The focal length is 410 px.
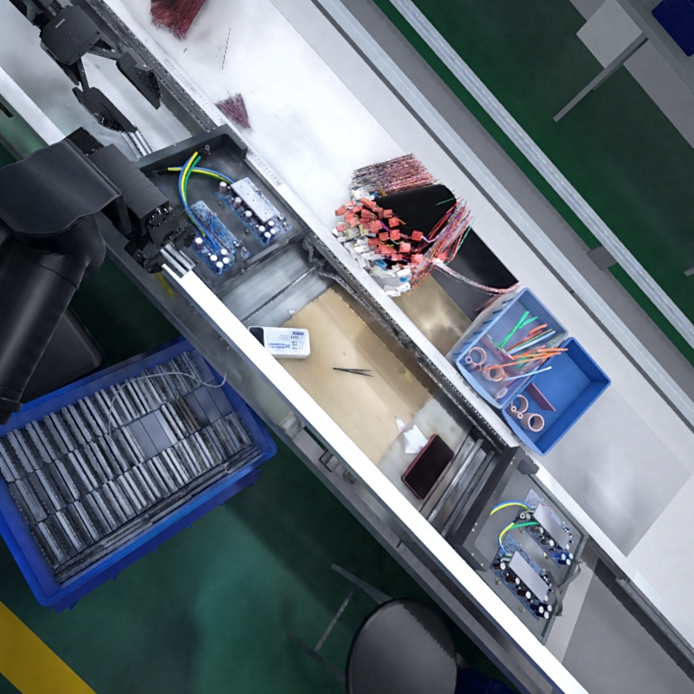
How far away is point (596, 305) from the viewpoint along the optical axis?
4.516ft

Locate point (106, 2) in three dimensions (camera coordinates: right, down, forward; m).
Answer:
(-0.570, -0.816, 0.960)

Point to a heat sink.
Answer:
(187,457)

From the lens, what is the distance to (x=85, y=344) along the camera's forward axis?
1.15 metres

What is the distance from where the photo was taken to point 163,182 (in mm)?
877

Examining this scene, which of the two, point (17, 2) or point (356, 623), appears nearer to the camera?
point (17, 2)

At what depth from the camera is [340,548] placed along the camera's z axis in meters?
1.51

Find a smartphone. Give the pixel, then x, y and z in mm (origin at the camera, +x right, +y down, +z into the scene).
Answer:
[435,464], at (225, 301, 1035)

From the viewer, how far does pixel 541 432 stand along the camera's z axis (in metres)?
1.10

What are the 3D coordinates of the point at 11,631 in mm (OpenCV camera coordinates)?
(-907, 768, 1097)

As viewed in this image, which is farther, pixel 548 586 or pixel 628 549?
pixel 628 549

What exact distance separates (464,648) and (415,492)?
3.448ft

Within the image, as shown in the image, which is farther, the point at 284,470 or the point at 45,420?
the point at 284,470

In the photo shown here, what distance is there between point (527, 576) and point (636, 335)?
1168 millimetres

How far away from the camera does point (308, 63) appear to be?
108.9cm

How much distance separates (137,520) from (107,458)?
0.18m

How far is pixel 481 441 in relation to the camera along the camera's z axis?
43.00 inches

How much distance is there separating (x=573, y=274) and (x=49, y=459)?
1.65m

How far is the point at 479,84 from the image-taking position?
1.51 m
